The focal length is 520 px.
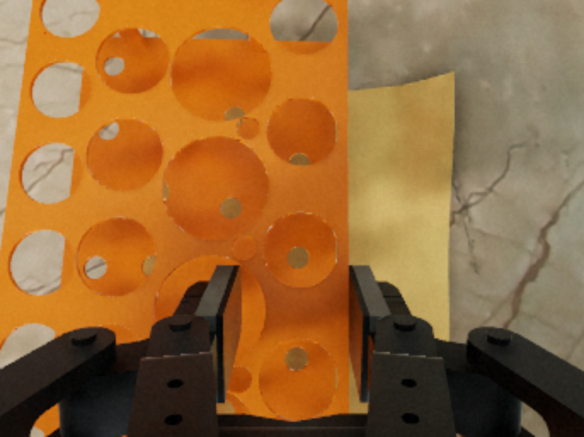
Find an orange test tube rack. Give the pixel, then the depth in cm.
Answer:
[307, 208], 15.2 cm

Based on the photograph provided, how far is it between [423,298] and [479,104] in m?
0.098

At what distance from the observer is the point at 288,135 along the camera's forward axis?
19.8 centimetres

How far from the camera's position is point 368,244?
0.239 metres

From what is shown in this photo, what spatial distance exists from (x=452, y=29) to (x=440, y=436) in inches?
9.03

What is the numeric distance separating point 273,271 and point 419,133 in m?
0.102

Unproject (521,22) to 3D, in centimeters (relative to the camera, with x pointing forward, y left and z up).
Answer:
(25.6, -11.7, 10.0)

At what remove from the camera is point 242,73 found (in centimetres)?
20.1

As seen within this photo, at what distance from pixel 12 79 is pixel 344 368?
20.9 cm

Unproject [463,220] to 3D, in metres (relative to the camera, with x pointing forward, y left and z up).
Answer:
(0.243, -0.081, 0.000)

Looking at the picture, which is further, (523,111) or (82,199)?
(523,111)

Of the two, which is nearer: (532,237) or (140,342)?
(140,342)

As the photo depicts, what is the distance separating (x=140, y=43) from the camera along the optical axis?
0.196 m

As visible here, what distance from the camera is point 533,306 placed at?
23.9 centimetres

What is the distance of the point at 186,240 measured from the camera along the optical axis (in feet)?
0.495

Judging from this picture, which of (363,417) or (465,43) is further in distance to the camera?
(465,43)

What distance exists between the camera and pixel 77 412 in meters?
0.106

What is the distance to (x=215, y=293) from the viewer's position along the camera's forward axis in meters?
0.134
